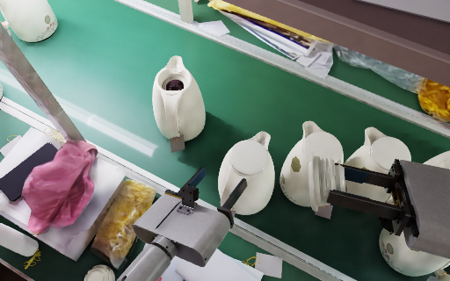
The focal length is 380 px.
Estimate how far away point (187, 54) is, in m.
1.240
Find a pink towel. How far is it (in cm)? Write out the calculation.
Location: (54, 187)
Endpoints: (29, 229), (91, 144)
Span in pixels = √((91 - 29)² + (229 - 144)²) = 105 px
True span ≈ 23.9 cm
Distance = focal length × true span / span in pixels = 380 × 23.9 / 105 = 86.5 cm
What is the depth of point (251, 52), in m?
1.233
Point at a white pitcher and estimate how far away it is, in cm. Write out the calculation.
Location: (178, 112)
Endpoints: (153, 110), (202, 95)
Span in pixels = √((202 - 153)² + (110 - 95)²) = 51 px
True span ≈ 13.3 cm
Distance = focal length × true span / span in pixels = 380 × 13.3 / 51 = 99.1 cm
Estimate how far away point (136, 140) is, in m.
1.091
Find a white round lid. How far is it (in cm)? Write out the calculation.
Location: (319, 184)
Endpoints: (308, 181), (345, 181)
Span in pixels = 345 - 308 = 37 px
True span ≈ 5.3 cm
Distance = focal length × true span / span in pixels = 380 × 5.3 / 37 = 54.4 cm
